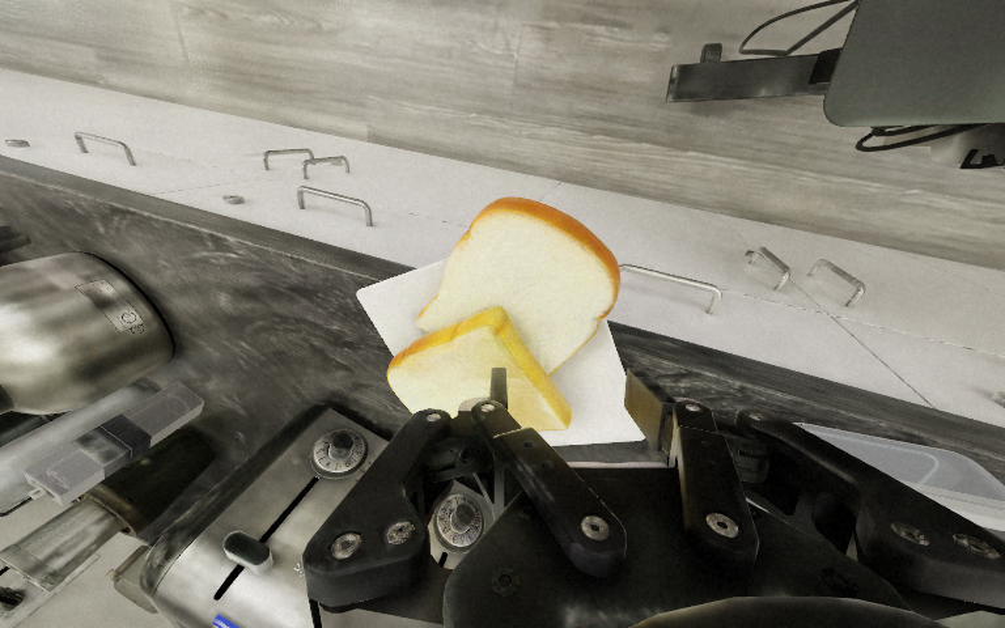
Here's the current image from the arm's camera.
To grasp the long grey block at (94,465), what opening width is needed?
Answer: Around 2.3 in, I'd say.
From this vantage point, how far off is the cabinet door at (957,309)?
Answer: 18.1 in.
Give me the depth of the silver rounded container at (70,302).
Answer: It's 13.5 in away.
